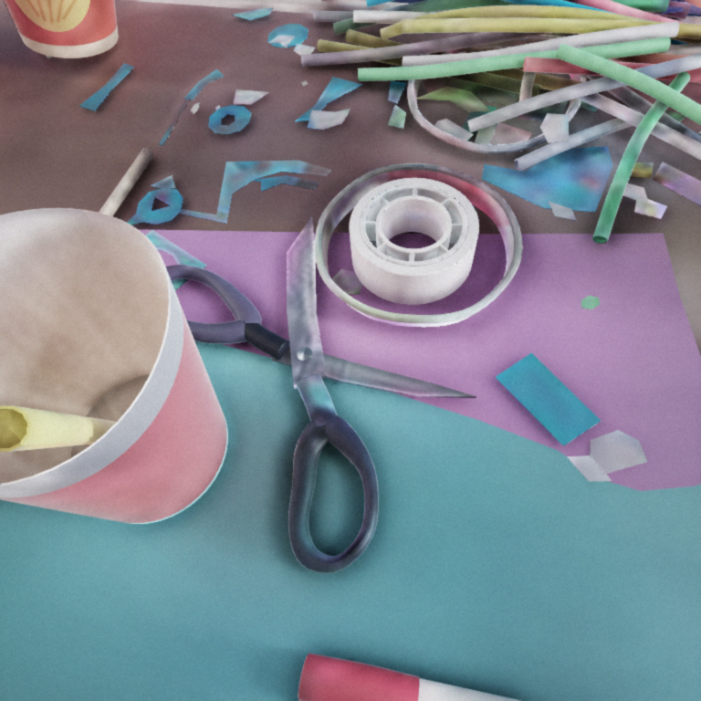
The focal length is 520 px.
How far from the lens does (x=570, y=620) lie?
15.6cm

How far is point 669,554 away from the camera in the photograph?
0.534 ft

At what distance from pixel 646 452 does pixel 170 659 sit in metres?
0.169

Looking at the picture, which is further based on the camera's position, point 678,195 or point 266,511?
point 678,195

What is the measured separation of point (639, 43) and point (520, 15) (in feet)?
0.201

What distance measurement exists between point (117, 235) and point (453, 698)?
0.500 ft

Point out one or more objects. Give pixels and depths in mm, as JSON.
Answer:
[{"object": "white tape roll", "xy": [425, 283], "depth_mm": 201}, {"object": "scissors", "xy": [312, 387], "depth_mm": 190}, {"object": "green straw", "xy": [645, 80], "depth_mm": 230}, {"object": "thin ring", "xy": [359, 190], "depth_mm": 239}, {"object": "blue paper scrap", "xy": [533, 392], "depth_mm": 190}]

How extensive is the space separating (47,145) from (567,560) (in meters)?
0.314

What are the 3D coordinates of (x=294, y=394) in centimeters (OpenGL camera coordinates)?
(-2.1, -1.7, -19.8)

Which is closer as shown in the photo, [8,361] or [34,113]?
[8,361]

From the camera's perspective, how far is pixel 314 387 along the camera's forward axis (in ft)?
0.625

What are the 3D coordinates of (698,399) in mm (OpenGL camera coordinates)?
(125, -18, -187)

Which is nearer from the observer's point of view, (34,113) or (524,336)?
(524,336)

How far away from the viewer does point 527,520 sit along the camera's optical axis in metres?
0.170

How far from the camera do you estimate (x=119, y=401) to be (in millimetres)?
195

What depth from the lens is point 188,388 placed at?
0.441 feet

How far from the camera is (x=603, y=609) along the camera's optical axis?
0.157 meters

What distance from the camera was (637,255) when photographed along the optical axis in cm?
21.9
